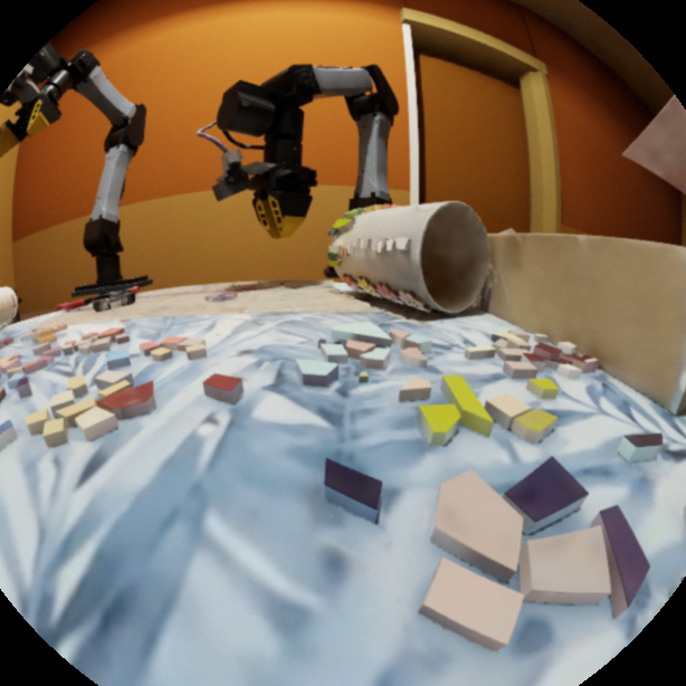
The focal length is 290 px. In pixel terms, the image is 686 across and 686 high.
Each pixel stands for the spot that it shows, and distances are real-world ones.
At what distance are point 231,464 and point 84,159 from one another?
1508 millimetres

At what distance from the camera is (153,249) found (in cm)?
90.7

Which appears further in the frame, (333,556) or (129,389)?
(129,389)

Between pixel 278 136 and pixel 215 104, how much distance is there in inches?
33.75

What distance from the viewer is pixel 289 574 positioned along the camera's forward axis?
43mm

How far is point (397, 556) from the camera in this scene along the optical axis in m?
0.047

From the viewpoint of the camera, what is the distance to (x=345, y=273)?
33.1cm

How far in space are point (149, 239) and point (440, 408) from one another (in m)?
1.195

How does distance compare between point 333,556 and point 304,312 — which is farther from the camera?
point 304,312

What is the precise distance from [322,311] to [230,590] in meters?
0.233

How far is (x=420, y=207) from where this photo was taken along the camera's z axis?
8.98 inches

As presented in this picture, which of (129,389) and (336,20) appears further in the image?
(336,20)

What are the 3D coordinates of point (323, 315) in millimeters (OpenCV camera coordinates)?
(-17, -23, 246)

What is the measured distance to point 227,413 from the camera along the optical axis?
0.097m

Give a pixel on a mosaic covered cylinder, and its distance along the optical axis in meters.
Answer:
(389,256), 0.243 meters

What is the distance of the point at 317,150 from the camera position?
89.1 cm

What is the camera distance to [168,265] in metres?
0.938

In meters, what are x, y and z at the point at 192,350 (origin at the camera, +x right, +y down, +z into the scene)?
(-0.082, 0.004, 0.143)
